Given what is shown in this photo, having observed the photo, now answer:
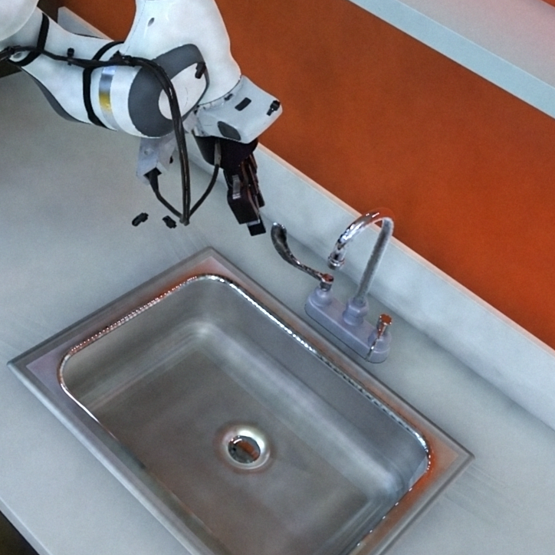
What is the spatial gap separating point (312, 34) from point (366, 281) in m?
0.345

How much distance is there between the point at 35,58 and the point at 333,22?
1.393 ft

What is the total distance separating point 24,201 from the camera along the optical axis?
1270mm

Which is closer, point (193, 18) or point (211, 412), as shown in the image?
point (193, 18)

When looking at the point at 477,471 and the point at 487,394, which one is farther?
the point at 487,394

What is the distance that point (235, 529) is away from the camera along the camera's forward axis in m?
1.093

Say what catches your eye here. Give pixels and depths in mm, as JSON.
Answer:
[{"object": "faucet spout", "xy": [333, 261], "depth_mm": 1049}, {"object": "faucet handle", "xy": [278, 234], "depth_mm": 1195}]

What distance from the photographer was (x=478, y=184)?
1.100 meters

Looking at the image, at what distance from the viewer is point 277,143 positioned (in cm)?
130.0

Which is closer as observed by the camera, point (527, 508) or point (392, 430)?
point (527, 508)

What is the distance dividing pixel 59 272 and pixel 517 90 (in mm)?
671

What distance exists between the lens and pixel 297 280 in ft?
4.193

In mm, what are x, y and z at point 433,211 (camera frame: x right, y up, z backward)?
(210, 89, -1165)

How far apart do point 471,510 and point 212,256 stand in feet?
1.644

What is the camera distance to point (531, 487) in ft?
3.623

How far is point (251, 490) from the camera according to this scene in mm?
1139

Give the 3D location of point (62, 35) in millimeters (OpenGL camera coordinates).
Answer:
(-233, 262, -916)

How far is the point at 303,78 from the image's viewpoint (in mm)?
1212
